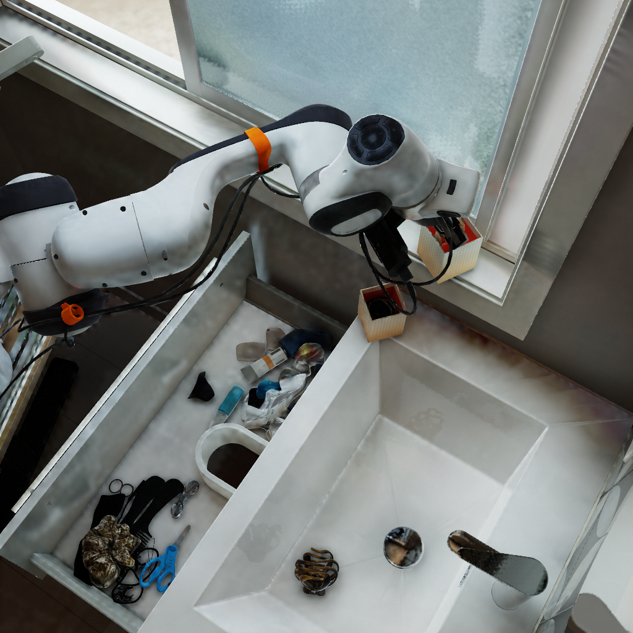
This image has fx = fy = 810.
1. What distance separates the faucet @ (522, 570) from the flat beige rounded rectangle @ (256, 348) in m? Just the number.
0.78
2. What distance separates the surface at (495, 286) from the camera in m? Just the number.
1.33
3. Tell me how far into the scene the brown patterned scrunchie @ (101, 552) sits, measured from the camera. Measure in m. Just the number.
1.46
4. Which one's nearer, the faucet @ (522, 570) or the flat beige rounded rectangle @ (256, 348)?
faucet
5. From the camera, how far is the surface at (352, 420) in m? Just the number.
1.44
6. How much deeper does the surface at (353, 281) sit in the image than the surface at (224, 163) in m? Just the number.
0.51
7. Is the surface at (117, 402) nearer than 0.68 m to the camera or not? Answer yes or no.
No.
8. Is the surface at (339, 246) less than 0.6 m from the camera? Answer yes or no.
No.
